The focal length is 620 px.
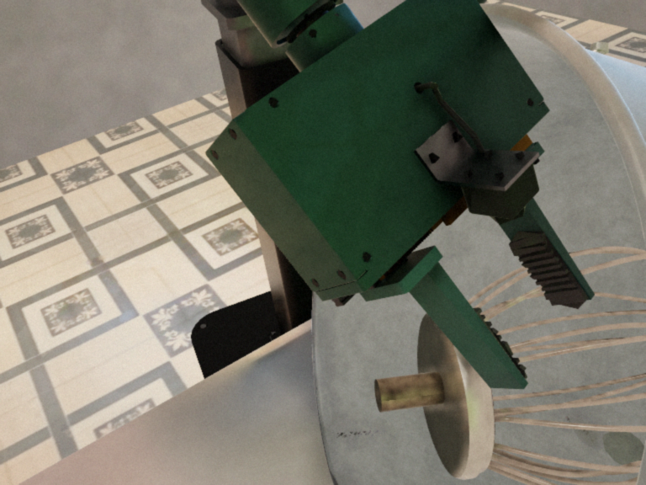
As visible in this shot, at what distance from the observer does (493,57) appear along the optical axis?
1.004 feet

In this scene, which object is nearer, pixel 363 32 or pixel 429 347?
pixel 363 32

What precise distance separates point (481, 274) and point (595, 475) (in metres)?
0.189

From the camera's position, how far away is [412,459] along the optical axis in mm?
488

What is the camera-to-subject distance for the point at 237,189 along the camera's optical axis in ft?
0.906

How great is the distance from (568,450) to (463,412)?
179 millimetres

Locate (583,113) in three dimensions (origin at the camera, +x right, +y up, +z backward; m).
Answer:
(0.198, 0.098, -0.467)

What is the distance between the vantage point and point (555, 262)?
12.49 inches

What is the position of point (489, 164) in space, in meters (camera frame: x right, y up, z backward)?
(0.073, 0.034, -0.268)

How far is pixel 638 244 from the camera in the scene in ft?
1.893

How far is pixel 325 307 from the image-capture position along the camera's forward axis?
529mm

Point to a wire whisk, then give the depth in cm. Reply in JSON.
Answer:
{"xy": [450, 413], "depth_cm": 43.7}

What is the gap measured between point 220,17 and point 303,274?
54.7 centimetres

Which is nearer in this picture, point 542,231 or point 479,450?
point 542,231

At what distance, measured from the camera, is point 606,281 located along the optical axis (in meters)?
0.593

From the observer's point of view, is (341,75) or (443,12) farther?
(443,12)

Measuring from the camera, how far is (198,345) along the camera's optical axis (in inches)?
48.44

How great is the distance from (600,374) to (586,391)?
23 mm
